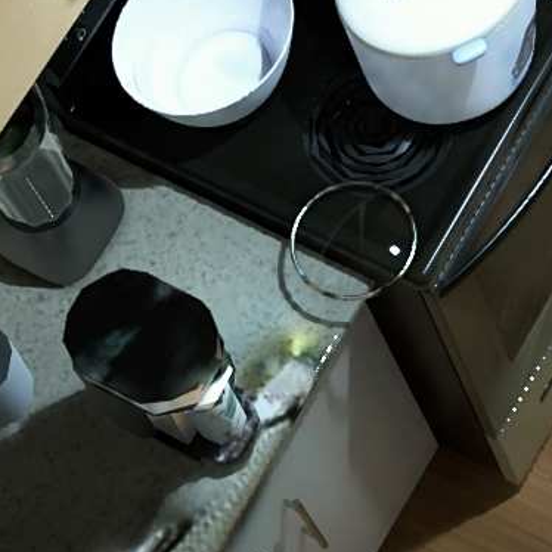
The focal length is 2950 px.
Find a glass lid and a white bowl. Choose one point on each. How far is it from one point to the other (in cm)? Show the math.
Glass lid: pixel (354, 248), depth ≈ 402.3 cm
White bowl: pixel (170, 36), depth ≈ 423.7 cm
Offset in the image plane ≈ 37.3 cm
Depth offset = 423.7 − 402.3 = 21.4 cm
Straight-line distance = √(offset in the image plane² + depth offset²) = √(37.3² + 21.4²) = 43.0 cm
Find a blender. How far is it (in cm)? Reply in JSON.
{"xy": [73, 254], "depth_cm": 415.9}
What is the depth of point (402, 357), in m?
4.46
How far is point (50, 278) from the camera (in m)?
4.19
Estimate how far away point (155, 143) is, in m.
4.21
